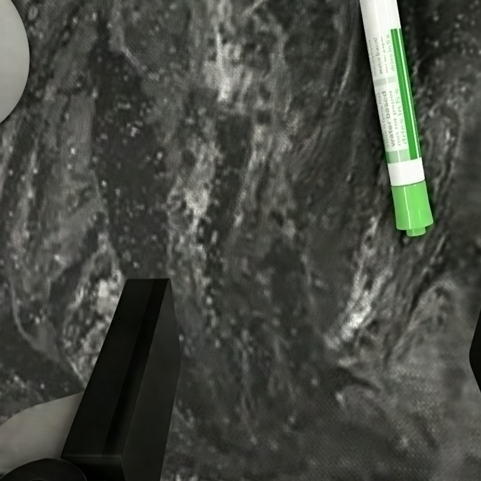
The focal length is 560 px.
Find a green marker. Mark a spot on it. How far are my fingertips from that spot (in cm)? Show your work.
Where the fingertips would meet: at (325, 302), depth ≈ 10.8 cm
Green marker: at (387, 51), depth ≈ 26.3 cm
Forward = object depth - fingertip depth = 26.3 - 10.8 = 15.5 cm
Right of the fingertips ≈ 4.2 cm
Down from the fingertips ≈ -10.2 cm
Distance = √(forward² + right² + down²) = √(15.5² + 4.2² + (-10.2)²) = 19.0 cm
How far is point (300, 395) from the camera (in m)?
0.316
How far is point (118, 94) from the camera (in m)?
0.281
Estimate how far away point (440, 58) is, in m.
0.281
